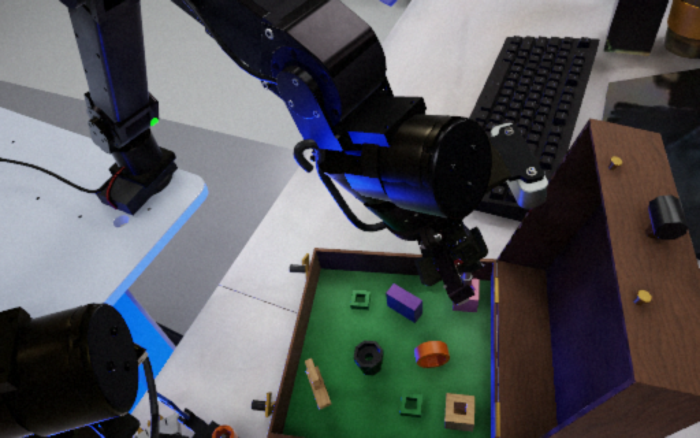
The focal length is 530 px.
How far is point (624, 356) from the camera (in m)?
0.39
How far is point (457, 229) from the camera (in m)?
0.42
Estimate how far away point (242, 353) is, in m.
0.58
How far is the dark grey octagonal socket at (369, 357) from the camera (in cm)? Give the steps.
True size ~ 3.3 cm
Opposite edges: (369, 341), (369, 374)
Apparent size = 374 - 341 = 33 px
Distance = focal length * true size / apparent size = 530 * 3.3 / 33 = 53.0 cm
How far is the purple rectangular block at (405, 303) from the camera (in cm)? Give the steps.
True size ~ 4.4 cm
Opposite edges: (387, 292), (422, 314)
Apparent size = sqrt((422 - 387)**2 + (314 - 292)**2) = 41 px
Distance = focal length * true size / apparent size = 530 * 4.4 / 41 = 56.9 cm
